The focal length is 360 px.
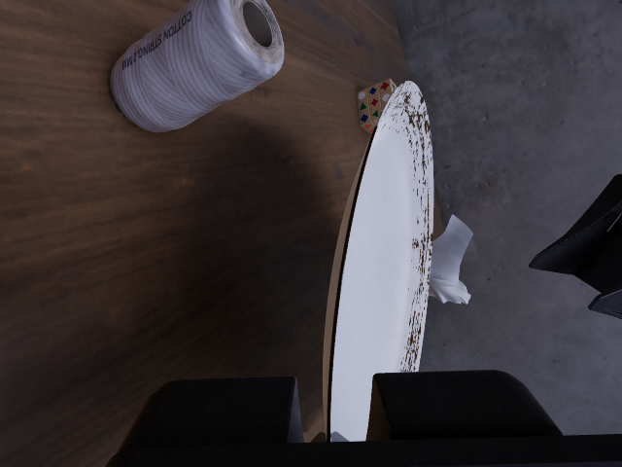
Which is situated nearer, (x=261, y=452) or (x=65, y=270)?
(x=261, y=452)

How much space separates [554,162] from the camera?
74.9cm

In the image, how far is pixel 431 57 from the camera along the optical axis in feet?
2.703

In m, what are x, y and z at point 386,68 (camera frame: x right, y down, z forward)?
(0.149, -0.327, 0.709)

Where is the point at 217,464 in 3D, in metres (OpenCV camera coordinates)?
(-0.009, 0.023, 0.036)

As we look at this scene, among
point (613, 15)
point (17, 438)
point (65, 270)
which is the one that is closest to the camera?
point (17, 438)

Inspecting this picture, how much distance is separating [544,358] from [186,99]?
3.115 feet

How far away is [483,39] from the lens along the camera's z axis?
2.521 feet

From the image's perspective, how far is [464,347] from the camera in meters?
0.915

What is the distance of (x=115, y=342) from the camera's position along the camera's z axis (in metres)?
0.195

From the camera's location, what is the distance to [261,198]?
1.049 ft

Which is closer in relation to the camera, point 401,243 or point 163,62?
point 163,62

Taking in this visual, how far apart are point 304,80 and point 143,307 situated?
322 millimetres

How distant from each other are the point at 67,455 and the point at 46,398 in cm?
3.0

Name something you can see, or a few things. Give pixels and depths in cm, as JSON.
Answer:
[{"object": "crumpled white paper", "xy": [456, 242], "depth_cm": 43.7}, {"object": "white plate", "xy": [386, 224], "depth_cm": 23.0}, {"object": "white thread spool", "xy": [174, 74], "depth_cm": 18.8}]

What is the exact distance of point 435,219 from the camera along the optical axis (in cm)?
83.5

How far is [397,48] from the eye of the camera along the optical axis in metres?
0.805
